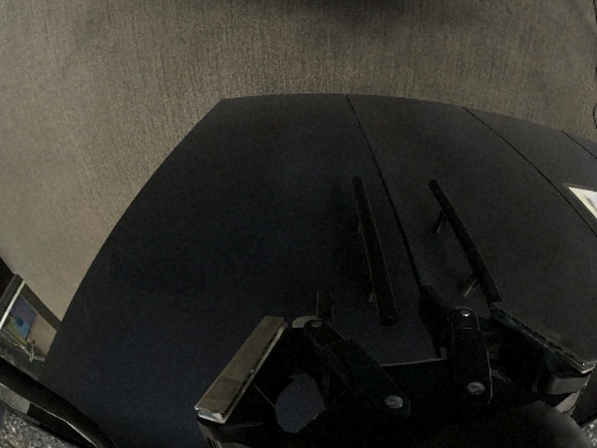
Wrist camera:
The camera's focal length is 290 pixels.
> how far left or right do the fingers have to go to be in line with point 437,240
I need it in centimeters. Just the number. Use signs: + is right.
7.7
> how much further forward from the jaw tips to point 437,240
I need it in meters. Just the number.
0.092
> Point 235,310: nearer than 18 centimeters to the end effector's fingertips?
Yes
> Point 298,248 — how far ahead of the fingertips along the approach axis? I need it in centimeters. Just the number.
8.0
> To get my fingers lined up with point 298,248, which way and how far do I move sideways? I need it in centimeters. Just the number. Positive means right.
-5.2
